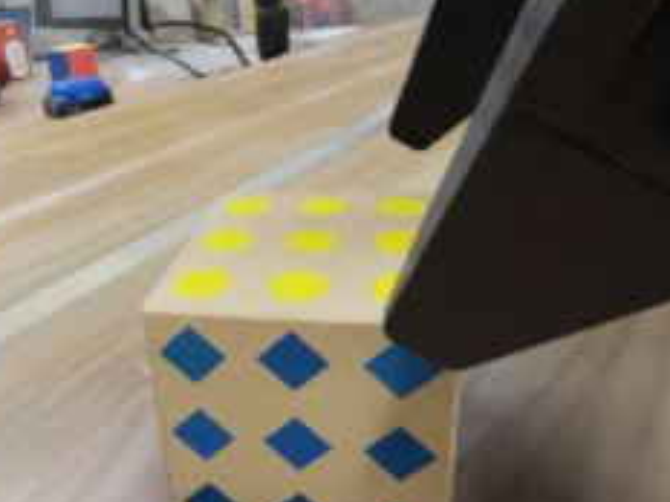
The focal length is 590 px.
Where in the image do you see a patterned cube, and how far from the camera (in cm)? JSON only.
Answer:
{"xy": [368, 425], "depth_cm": 11.1}

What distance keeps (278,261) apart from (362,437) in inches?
1.40

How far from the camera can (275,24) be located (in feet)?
2.68

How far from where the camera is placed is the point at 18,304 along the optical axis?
21.2 cm

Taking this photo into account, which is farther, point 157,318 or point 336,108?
point 336,108

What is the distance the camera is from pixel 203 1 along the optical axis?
1.24 metres

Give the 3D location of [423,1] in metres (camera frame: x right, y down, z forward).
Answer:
(0.177, -0.534, 1.265)

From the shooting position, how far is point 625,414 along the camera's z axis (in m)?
0.17

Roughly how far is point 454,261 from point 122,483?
11.2 centimetres

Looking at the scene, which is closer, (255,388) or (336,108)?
(255,388)

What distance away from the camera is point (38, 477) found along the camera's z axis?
0.14m

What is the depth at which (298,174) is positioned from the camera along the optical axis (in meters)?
0.33

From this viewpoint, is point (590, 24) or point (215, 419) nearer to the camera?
point (590, 24)

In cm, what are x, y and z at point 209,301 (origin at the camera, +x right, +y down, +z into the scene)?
(-2.3, 0.9, 10.5)

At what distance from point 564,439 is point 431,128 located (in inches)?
3.21

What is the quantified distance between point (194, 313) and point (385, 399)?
0.04 meters

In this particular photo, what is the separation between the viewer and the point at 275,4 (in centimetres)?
81.9

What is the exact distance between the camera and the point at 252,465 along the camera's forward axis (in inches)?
4.66
